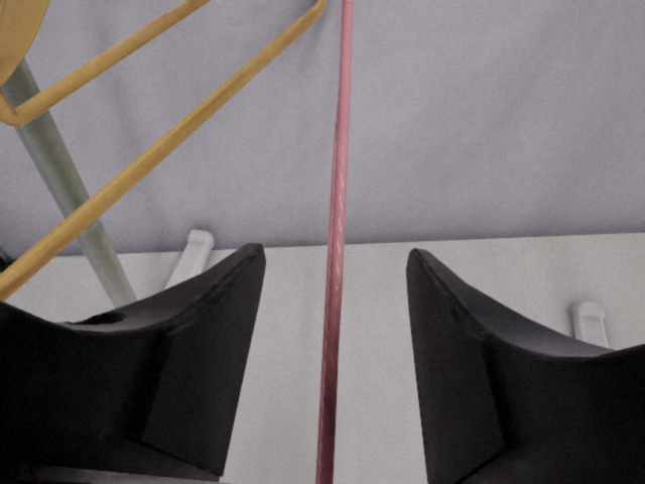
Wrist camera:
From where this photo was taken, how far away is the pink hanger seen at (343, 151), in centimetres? Looks like 15.3 centimetres.
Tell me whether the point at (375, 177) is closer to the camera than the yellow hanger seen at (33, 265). No.
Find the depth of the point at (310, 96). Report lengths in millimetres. The point at (310, 96) sits about 479 millimetres away.
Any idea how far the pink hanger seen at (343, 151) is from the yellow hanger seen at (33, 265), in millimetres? Roughly 169 millimetres in a straight line.
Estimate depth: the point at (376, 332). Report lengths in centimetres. The camera is 55.7 centimetres from the point at (376, 332).
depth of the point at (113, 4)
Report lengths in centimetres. The point at (113, 4) sits about 39.5 centimetres away.
